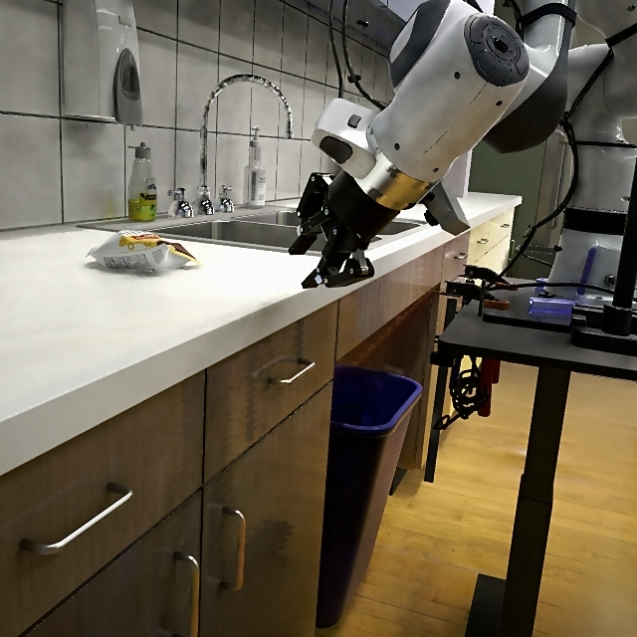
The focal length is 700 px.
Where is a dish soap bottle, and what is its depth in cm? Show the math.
Position in the image: (138, 195)
Endpoints: (142, 158), (142, 221)
Apparent span = 221 - 158 = 63 px
Actual span ~ 13.0 cm
Depth = focal length * actual span / apparent span = 700 * 13.0 / 63 = 144.4 cm
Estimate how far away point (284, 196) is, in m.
2.363
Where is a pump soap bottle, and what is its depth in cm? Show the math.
Position in the image: (257, 189)
Endpoints: (254, 147), (254, 208)
Apparent span = 208 - 147 = 61 px
Actual span ~ 16.6 cm
Depth = focal length * actual span / apparent span = 700 * 16.6 / 61 = 190.5 cm
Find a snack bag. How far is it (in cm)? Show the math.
Position in the image: (153, 258)
Endpoints: (93, 247), (191, 254)
Apparent span = sqrt((191 - 93)**2 + (254 - 247)**2) = 98 px
Actual span ~ 13.7 cm
Depth = focal length * actual span / apparent span = 700 * 13.7 / 98 = 97.9 cm
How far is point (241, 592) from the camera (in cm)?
93.4
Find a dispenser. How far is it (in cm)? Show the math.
Position in the image: (124, 79)
Endpoints: (122, 51), (129, 125)
Apparent span = sqrt((129 - 122)**2 + (125 - 51)**2) = 74 px
Actual span ~ 13.3 cm
Depth = focal length * actual span / apparent span = 700 * 13.3 / 74 = 125.8 cm
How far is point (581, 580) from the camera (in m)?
1.808
